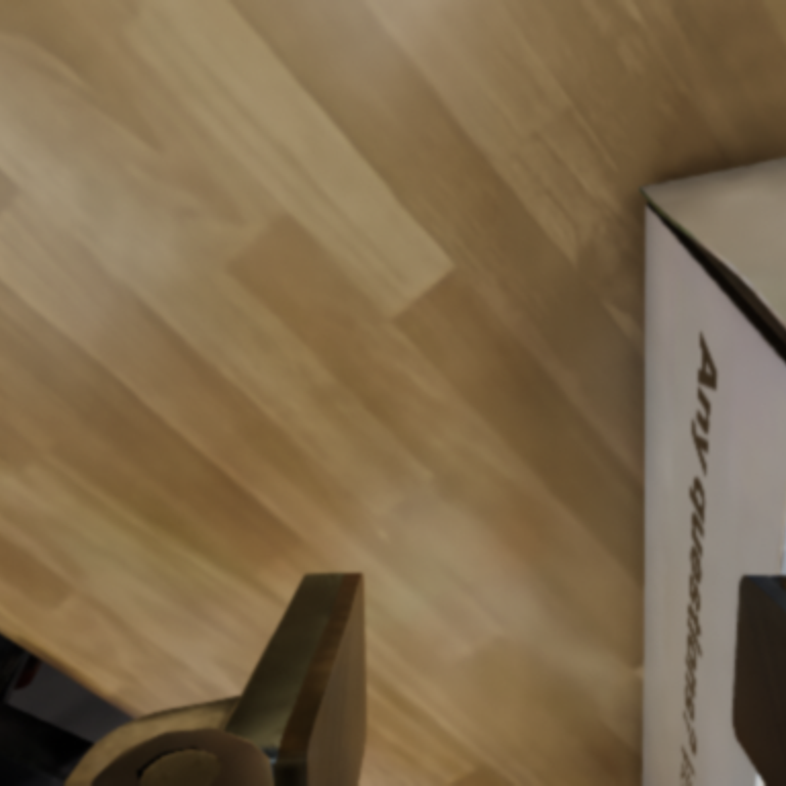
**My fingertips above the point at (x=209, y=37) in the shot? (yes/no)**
No.

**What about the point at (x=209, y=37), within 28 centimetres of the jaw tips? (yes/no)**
yes

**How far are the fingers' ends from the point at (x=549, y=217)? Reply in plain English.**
Measured at the fingertips, my distance to the point at (x=549, y=217) is 15.6 centimetres.

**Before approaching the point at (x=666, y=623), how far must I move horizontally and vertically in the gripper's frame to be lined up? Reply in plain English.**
The in-plane displacement from the gripper axis to the point at (x=666, y=623) amounts to 6.3 centimetres right and 7.2 centimetres down.

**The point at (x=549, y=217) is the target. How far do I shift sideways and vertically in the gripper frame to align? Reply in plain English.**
Aligning the claw with the point at (x=549, y=217) in gripper coordinates takes 1.8 centimetres right and 6.3 centimetres up.

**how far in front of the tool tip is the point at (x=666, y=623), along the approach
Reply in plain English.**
Depth-wise, along the approach, the point at (x=666, y=623) lies in front of the fingers by 16.1 centimetres.

